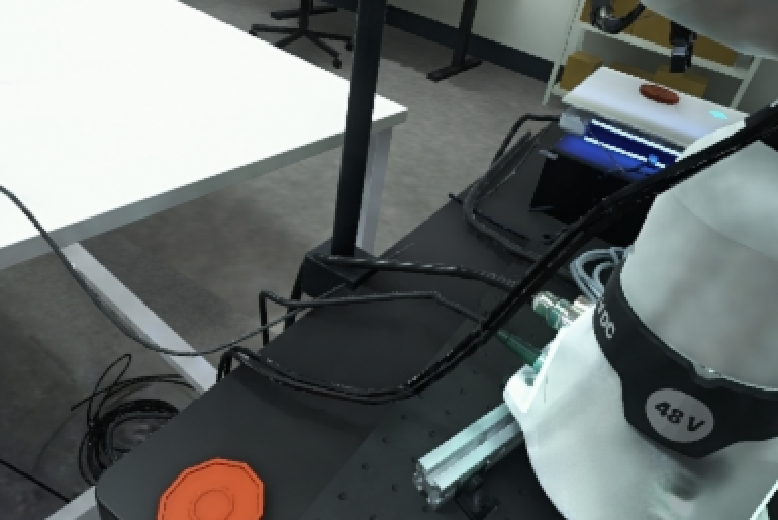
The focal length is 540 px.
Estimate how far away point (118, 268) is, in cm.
151.7
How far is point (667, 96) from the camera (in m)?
0.85
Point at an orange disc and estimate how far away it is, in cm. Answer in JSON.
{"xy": [195, 514], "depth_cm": 33.5}
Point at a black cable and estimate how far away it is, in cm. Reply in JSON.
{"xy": [481, 276], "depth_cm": 50.2}
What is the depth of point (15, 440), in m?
1.07
